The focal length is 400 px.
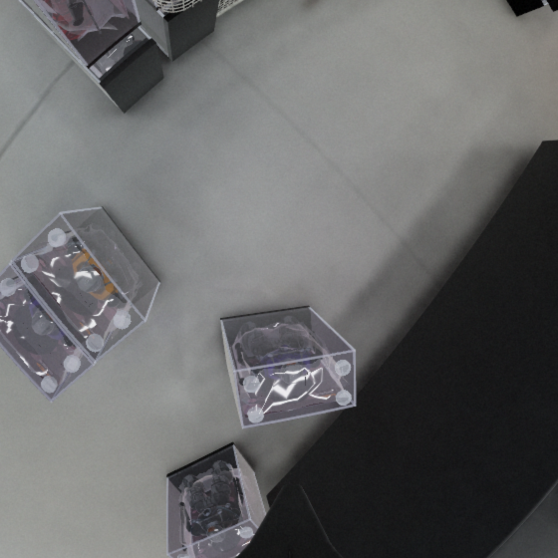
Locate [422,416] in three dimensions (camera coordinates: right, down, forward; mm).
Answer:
(109, 104, 275)

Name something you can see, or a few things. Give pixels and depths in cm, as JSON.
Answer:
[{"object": "case", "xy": [283, 358], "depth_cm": 26.2}]

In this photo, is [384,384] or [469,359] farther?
[384,384]

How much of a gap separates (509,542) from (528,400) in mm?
91

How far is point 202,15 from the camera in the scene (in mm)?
250

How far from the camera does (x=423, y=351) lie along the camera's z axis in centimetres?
32.1

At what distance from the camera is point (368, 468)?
0.928 feet

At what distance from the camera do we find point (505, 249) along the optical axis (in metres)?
0.311

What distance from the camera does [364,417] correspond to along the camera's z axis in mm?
329

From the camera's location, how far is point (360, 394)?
355 mm

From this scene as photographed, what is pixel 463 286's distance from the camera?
1.082ft

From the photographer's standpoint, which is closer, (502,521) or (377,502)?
(502,521)

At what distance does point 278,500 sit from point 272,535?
17 millimetres

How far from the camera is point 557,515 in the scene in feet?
0.551

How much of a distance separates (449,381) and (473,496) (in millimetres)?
98

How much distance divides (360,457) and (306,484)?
0.065 meters

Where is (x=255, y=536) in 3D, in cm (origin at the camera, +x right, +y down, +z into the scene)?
(-0.5, 4.8, 6.3)
